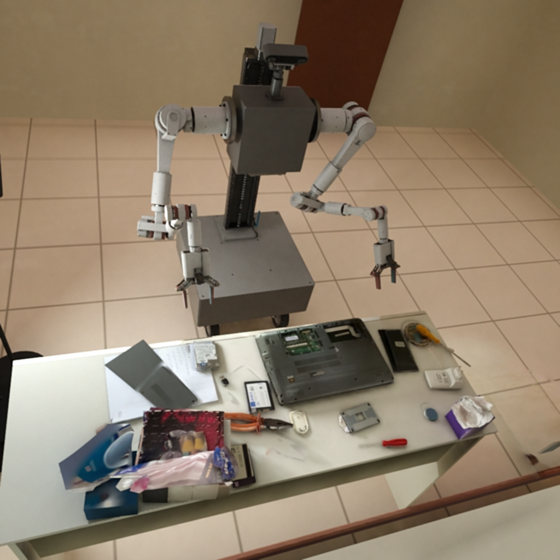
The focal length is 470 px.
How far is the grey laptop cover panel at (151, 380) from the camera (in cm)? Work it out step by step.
True size ≈ 11.4 cm
Edges: (138, 393), (168, 366)
Size in pixels = sqrt((168 - 138)^2 + (393 - 366)^2) = 40 px
Depth = focal length * true size / size in pixels = 470 * 11.4 / 40 = 133.9 cm
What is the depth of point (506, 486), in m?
2.05
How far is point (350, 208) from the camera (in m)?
1.89
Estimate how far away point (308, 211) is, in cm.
202.7
